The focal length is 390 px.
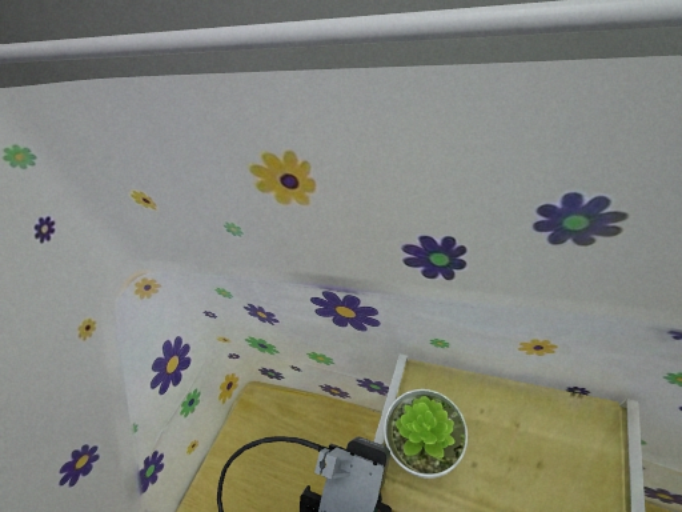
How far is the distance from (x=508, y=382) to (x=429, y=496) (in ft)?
0.602

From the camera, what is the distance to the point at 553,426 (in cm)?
49.2

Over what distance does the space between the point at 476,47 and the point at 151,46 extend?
182.9 cm

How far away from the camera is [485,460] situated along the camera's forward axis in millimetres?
480

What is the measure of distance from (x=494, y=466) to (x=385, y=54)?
194.2cm

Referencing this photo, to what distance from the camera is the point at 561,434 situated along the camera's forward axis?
48.5 centimetres

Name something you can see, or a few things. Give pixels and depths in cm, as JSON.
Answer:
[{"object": "bright green succulent", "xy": [414, 440], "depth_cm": 41.3}]

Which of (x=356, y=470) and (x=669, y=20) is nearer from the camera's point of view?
(x=669, y=20)

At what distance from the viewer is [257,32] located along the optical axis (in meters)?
0.307

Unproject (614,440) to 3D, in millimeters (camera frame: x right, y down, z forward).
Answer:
(335, 226, 472)

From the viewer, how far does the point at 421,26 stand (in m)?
0.267

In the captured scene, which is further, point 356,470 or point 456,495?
point 456,495

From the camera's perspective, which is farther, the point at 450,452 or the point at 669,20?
the point at 450,452

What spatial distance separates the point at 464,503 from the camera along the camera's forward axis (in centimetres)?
45.7

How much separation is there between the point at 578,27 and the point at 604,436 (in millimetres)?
469

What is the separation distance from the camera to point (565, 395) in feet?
1.683

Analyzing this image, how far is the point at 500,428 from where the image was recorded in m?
0.500

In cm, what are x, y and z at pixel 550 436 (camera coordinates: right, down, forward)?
(26.4, 22.7, 48.5)
